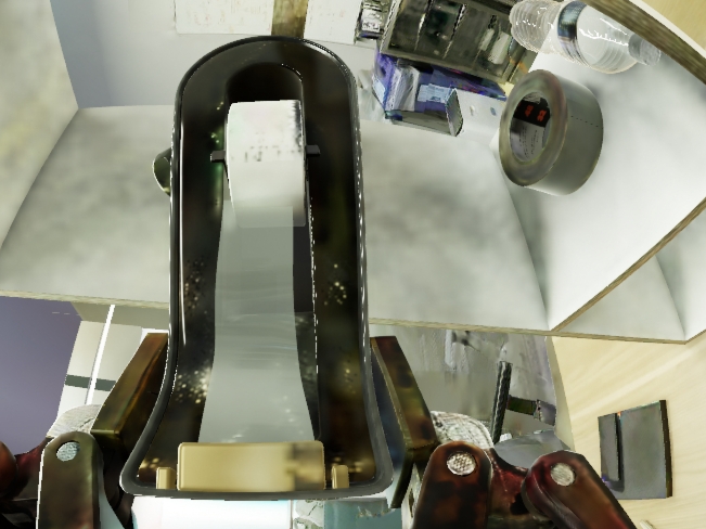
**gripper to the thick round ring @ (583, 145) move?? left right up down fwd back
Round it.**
Right: 10 in / up: 2 in / forward: 9 in.

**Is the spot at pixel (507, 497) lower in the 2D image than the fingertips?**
Yes.

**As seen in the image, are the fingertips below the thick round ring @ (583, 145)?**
Yes.

